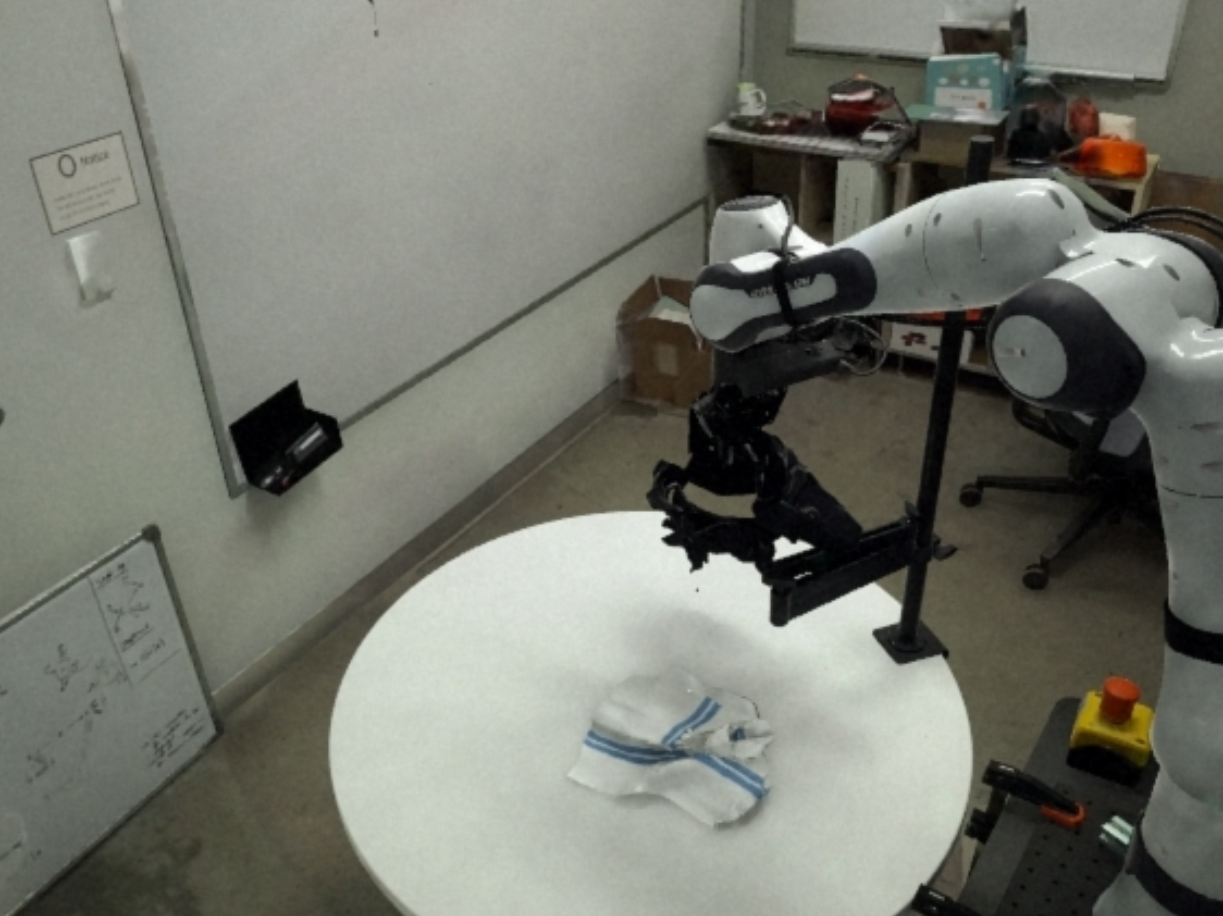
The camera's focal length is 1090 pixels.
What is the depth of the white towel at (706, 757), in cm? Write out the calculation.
True size ≈ 25.8 cm
Edge pixels: (594, 709), (772, 785)
Apparent size = √((772 - 594)² + (785 - 709)²) = 194 px
Distance = focal length · true size / apparent size = 1090 · 25.8 / 194 = 145.0 cm
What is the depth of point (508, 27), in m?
2.740
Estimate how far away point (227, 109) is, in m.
2.124
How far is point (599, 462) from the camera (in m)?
3.400
